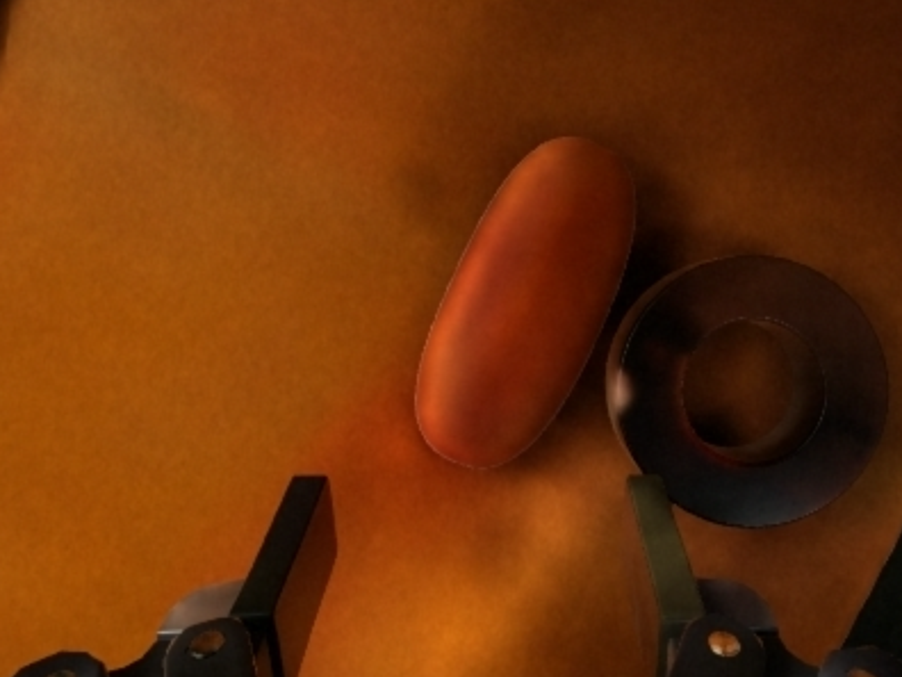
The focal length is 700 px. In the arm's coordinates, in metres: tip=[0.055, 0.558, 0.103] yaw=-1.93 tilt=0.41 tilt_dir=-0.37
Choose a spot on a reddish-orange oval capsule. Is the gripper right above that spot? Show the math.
Reddish-orange oval capsule: pixel (495, 320)
Where the gripper would land: (483, 461)
Offset right in the picture ≈ 0.003 m
Offset up in the picture ≈ 0.038 m
Picture right, in the arm's axes = (cos(yaw), sin(yaw)) = (cos(-1.93), sin(-1.93)) = (-0.352, -0.936)
Picture up, in the arm's axes = (-sin(yaw), cos(yaw)) = (0.936, -0.352)
Move = offset right × picture right + offset up × picture up = 0.003 × (-0.352, -0.936) + 0.038 × (0.936, -0.352) = (0.035, -0.016) m
Target = tip + move = (0.055, 0.558) + (0.035, -0.016) = (0.090, 0.542) m
Distance to move = √(0.035² + (-0.016)²) = 0.038 m
Lined up (within 0.02 m)? 0.038 ≥ 0.02, so no
